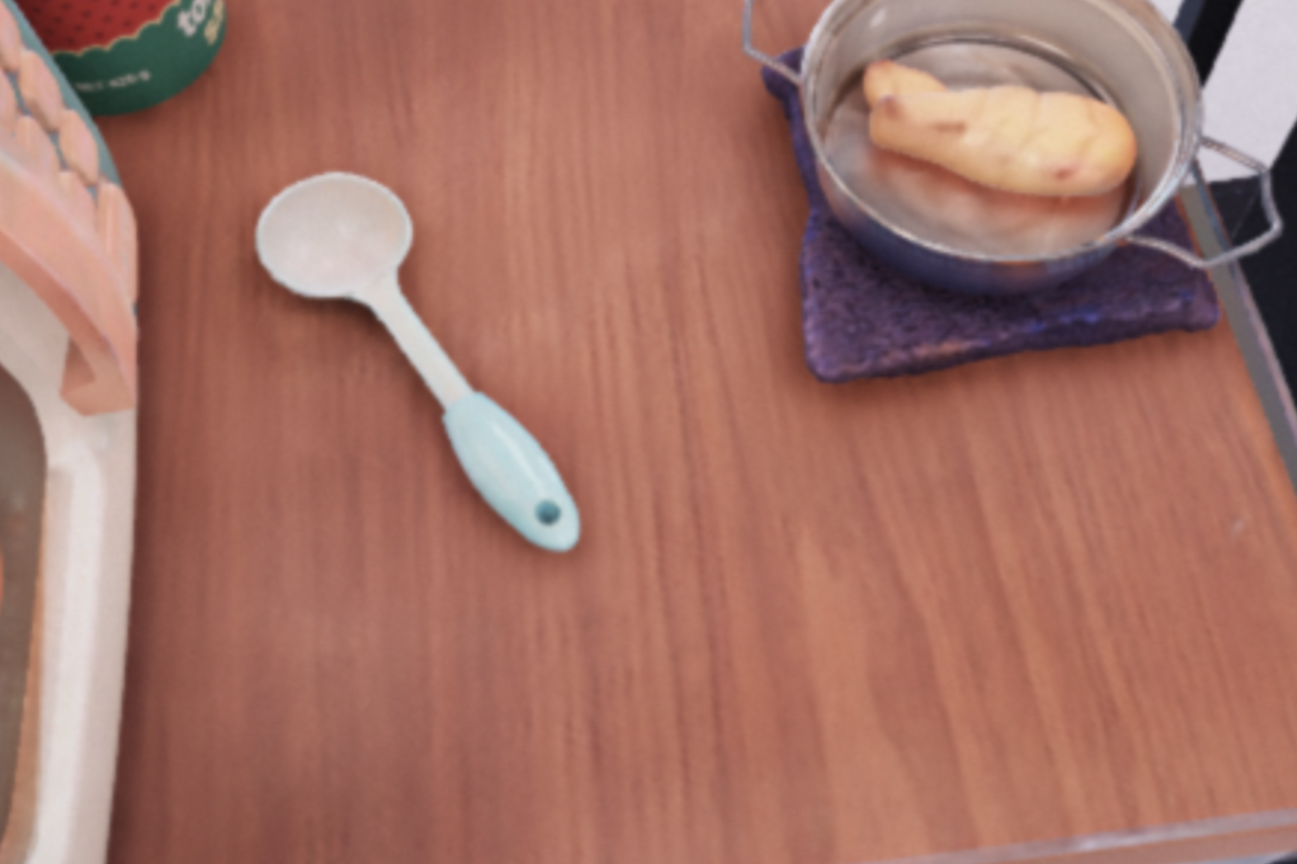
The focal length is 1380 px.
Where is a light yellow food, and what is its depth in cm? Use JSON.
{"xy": [1099, 149], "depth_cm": 35.3}
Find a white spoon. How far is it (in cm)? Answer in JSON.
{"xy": [336, 230], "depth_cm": 39.7}
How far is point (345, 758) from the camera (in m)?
0.326
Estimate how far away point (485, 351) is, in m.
0.377
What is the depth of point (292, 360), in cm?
38.1
